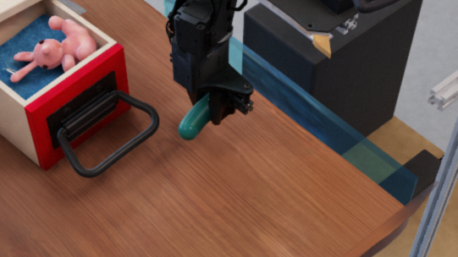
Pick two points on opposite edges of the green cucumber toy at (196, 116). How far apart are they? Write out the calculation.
Physical size ≈ 2.1 cm
Edges: (188, 110), (206, 125)
Size in the image = √((206 - 188)² + (125 - 110)²) = 23 px
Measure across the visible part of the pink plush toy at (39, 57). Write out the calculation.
Physical size ≈ 8.6 cm
Edges: (10, 79), (82, 27)
Size in the image = √((82 - 10)² + (79 - 27)²) = 89 px
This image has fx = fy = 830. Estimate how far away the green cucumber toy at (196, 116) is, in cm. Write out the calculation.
Distance = focal length × physical size / size in the image = 830 × 2.1 / 23 = 75.8 cm
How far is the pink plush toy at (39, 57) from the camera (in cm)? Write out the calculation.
Distance = focal length × physical size / size in the image = 830 × 8.6 / 89 = 80.2 cm
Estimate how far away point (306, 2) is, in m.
0.931
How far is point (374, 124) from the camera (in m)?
1.526
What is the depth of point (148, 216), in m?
0.779
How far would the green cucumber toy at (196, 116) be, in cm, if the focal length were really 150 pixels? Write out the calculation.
Distance = focal length × physical size / size in the image = 150 × 2.1 / 23 = 13.7 cm
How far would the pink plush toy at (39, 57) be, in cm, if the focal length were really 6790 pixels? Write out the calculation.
Distance = focal length × physical size / size in the image = 6790 × 8.6 / 89 = 656.1 cm
